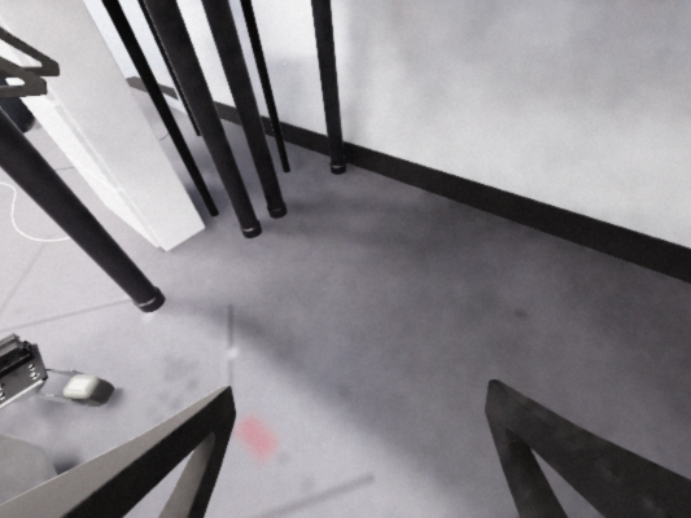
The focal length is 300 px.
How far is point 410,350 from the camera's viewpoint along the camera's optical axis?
1.948 feet

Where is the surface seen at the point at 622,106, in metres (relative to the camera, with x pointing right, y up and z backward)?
(0.532, 0.291, -0.555)

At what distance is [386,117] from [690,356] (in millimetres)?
882

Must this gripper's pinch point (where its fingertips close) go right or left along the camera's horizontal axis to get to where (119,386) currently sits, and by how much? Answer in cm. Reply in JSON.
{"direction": "left", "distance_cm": 43.6}

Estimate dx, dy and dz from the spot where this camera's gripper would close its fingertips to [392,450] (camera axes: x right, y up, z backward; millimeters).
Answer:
(71, -258, -374)

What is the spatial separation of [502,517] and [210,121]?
0.85 meters

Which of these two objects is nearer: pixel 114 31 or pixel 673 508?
pixel 673 508

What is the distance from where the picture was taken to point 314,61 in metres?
0.96

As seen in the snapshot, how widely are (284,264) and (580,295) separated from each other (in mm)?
693

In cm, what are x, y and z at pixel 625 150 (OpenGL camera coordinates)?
(57.1, 22.0, -59.0)

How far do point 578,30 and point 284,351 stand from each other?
0.82 metres

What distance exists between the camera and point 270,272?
0.77 m

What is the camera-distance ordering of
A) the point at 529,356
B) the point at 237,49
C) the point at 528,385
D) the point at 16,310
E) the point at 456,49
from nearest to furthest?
the point at 528,385, the point at 529,356, the point at 237,49, the point at 456,49, the point at 16,310

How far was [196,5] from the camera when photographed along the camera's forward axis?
1156 millimetres

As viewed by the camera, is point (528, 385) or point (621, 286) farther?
point (621, 286)

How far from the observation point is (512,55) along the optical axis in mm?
619

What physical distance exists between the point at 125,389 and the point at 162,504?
229 mm

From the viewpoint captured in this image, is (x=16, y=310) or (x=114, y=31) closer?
(x=16, y=310)

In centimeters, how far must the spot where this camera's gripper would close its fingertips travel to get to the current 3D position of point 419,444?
46.6

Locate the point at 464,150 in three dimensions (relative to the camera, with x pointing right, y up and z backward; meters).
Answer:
(0.328, 0.296, -0.811)

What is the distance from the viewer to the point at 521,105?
662mm

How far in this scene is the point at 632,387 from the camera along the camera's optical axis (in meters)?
0.51

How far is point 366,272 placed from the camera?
744 millimetres

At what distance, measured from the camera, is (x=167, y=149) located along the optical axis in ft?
4.30

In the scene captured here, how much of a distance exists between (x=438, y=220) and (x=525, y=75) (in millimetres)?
381

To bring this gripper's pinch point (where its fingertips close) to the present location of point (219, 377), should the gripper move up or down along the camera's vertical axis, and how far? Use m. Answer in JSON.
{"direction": "down", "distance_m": 0.180}

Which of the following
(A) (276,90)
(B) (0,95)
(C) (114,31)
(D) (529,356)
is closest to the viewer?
(B) (0,95)
